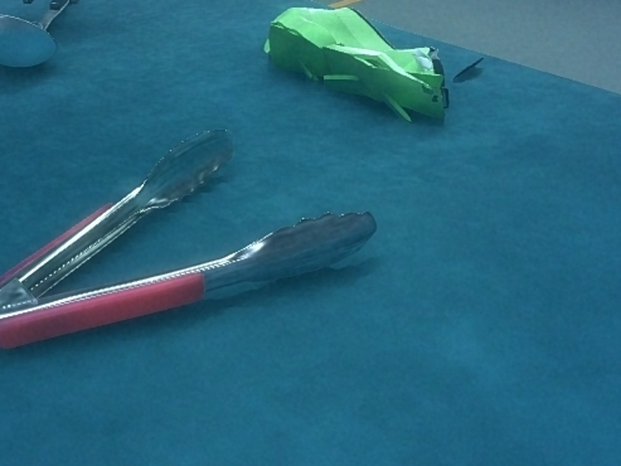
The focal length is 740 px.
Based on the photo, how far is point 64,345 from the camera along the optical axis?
1.141ft

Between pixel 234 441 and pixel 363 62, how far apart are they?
0.360 metres

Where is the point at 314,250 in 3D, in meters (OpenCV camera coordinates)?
(0.002, 0.009, 0.391)

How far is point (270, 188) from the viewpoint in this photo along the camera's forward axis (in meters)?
0.481

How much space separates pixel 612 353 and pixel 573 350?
19mm

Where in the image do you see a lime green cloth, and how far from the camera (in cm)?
(320, 34), 61.4 cm

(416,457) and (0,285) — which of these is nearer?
(416,457)

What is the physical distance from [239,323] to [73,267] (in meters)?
0.099

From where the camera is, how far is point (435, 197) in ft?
1.582

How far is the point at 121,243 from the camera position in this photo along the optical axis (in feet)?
1.380

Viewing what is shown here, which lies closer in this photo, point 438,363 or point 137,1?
point 438,363

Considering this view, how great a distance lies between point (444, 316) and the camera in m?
0.382

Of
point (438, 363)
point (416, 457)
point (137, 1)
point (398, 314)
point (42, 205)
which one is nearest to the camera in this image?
point (416, 457)

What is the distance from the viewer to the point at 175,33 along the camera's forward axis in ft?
2.361

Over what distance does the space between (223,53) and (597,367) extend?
45.1cm

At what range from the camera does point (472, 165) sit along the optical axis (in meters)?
0.521

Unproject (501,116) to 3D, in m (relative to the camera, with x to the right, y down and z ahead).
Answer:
(0.150, -0.091, 0.591)

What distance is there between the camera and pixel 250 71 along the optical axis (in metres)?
0.647
